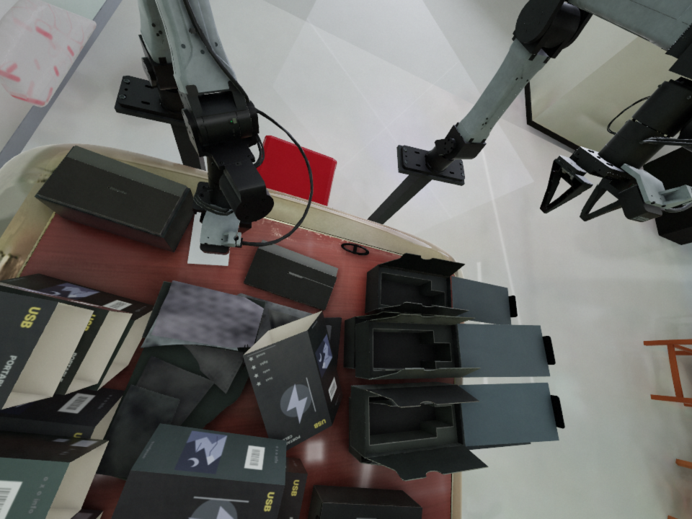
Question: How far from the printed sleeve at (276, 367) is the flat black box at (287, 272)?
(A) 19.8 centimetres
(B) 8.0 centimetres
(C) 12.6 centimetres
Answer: A

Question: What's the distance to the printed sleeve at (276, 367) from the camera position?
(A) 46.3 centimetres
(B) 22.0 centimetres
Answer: A

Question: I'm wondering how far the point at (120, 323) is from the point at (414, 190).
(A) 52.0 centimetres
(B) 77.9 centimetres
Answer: B

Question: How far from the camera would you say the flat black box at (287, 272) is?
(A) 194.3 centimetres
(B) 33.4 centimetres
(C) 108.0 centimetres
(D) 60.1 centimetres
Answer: D

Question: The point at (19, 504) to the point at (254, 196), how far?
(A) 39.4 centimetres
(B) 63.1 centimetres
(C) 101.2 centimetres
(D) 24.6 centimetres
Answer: A

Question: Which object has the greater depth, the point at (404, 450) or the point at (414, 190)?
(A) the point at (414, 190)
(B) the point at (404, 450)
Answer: A

